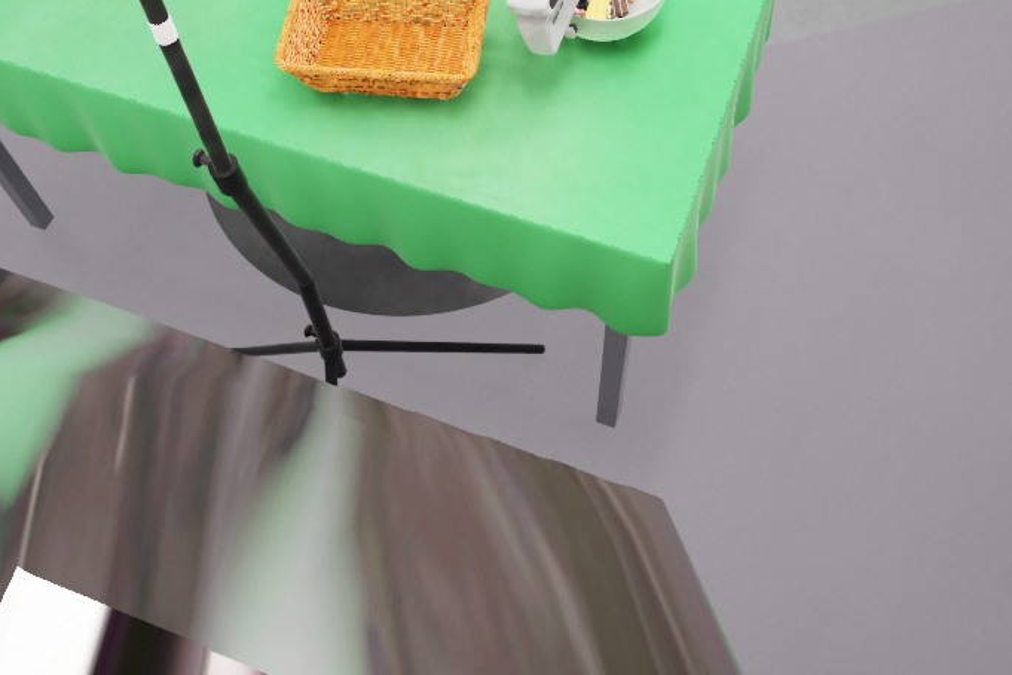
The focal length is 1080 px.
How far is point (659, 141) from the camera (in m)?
1.581
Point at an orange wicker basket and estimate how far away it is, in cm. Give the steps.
Location: (394, 58)
Opposite edges: (283, 26), (482, 38)
Size in the image = sqrt((482 - 283)**2 + (38 - 26)**2) = 199 px
Real size ~ 30.1 cm
Distance = focal length * real size / size in the image = 1080 * 30.1 / 199 = 163.4 cm
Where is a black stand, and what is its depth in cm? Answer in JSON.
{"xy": [226, 171], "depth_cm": 120.2}
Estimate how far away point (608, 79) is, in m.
1.648
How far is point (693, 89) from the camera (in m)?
1.628
